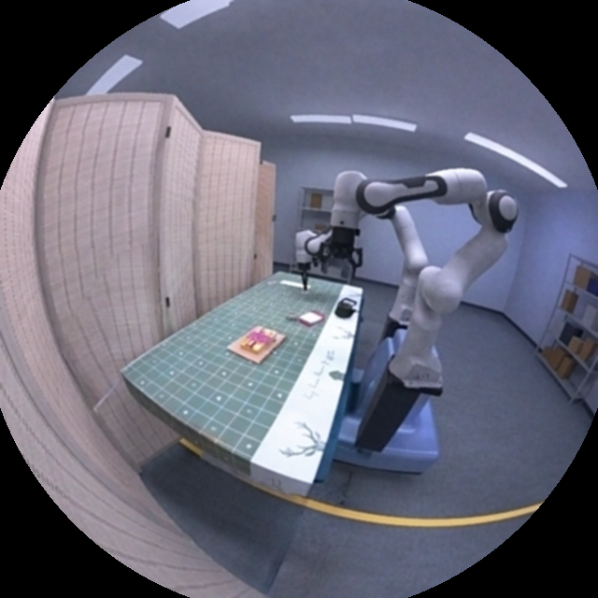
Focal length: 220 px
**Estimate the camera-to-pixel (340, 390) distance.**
0.650 meters from the camera.

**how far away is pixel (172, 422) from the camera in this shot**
0.483 meters or so.

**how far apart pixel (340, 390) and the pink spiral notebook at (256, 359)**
roughly 0.306 meters

